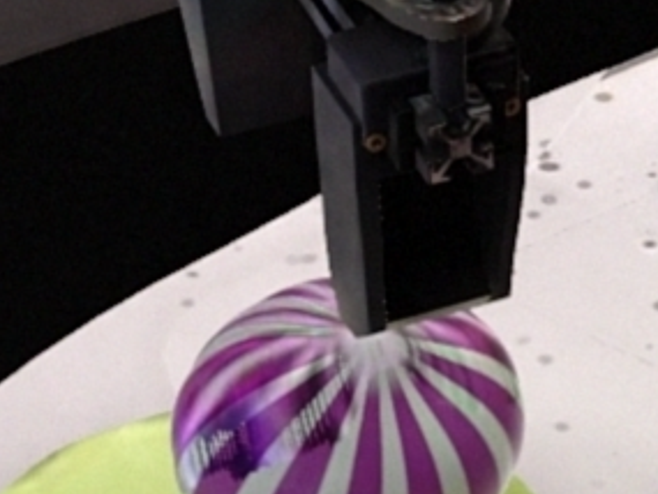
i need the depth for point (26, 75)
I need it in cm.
126 centimeters.

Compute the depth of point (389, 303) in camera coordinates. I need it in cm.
85 centimeters.

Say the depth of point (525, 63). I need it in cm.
126 centimeters.

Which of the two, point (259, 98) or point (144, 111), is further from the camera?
Point (144, 111).

